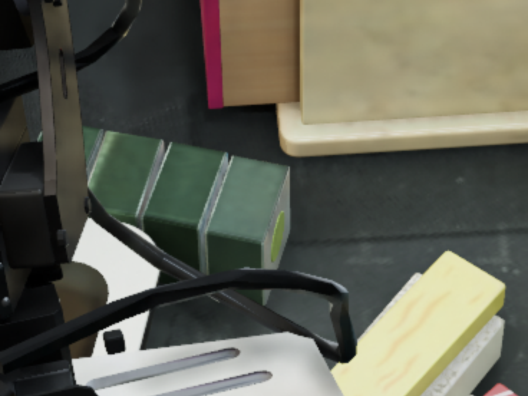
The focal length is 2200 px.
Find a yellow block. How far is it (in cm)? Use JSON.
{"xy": [392, 347], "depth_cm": 72.1}
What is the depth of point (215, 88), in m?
0.807
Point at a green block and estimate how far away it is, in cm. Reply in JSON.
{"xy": [237, 240], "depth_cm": 74.6}
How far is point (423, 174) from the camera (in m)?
0.814
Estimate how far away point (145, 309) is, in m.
0.461
